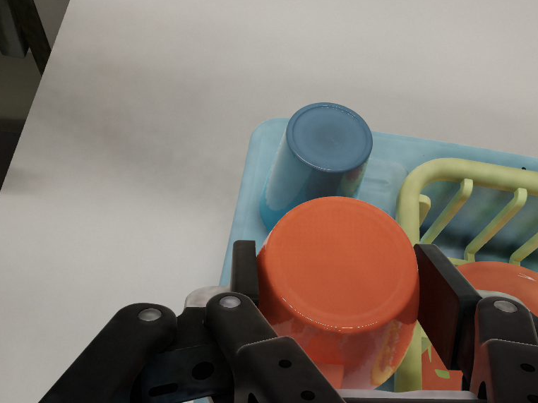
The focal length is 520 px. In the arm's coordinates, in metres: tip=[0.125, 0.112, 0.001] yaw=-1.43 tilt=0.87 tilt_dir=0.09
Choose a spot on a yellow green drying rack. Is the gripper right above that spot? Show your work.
Yellow green drying rack: at (409, 195)
Spot straight below the gripper: (307, 304)
Offset right in the picture ≈ 0.047 m
Offset up in the picture ≈ 0.049 m
Picture right, in the arm's axes = (cos(yaw), sin(yaw)) = (cos(-1.43), sin(-1.43)) = (0.140, -0.990)
Picture up, in the arm's axes = (-sin(yaw), cos(yaw)) = (0.990, 0.140)
Move = offset right * picture right + offset up * picture up = 0.047 * (0.140, -0.990) + 0.049 * (0.990, 0.140) = (0.055, -0.040) m
Goal = tip + move = (0.125, 0.112) + (0.055, -0.040) = (0.180, 0.072) m
Length of the move = sqrt(0.055^2 + (-0.040)^2) = 0.068 m
Lined up (within 0.02 m)? 0.068 >= 0.02, so no
